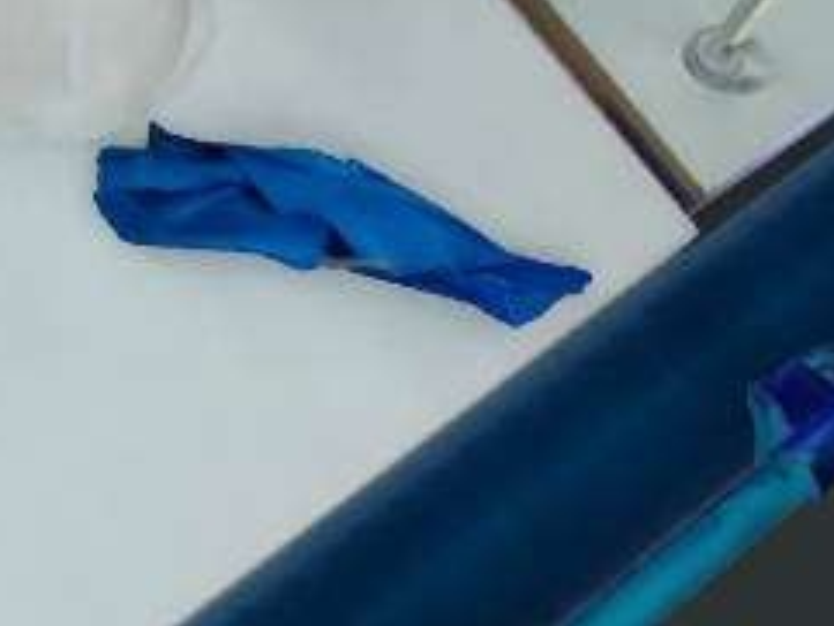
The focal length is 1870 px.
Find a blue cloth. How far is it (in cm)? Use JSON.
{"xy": [288, 216], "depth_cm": 79.7}
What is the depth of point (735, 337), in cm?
110.1
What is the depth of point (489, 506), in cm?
102.4
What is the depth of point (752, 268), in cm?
108.5
